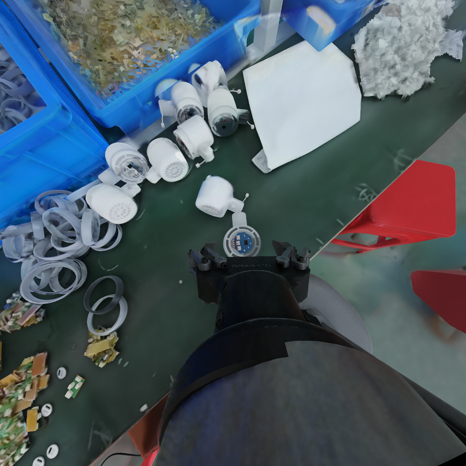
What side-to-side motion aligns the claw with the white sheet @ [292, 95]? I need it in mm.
Right 108 mm
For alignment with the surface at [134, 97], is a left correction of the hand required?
Yes
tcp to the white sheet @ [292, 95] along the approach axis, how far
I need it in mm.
170 mm
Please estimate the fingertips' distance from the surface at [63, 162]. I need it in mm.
344 mm
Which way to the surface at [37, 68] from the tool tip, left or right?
Left
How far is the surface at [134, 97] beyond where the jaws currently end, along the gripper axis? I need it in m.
0.073 m
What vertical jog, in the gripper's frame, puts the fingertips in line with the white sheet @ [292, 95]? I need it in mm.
Up 283 mm
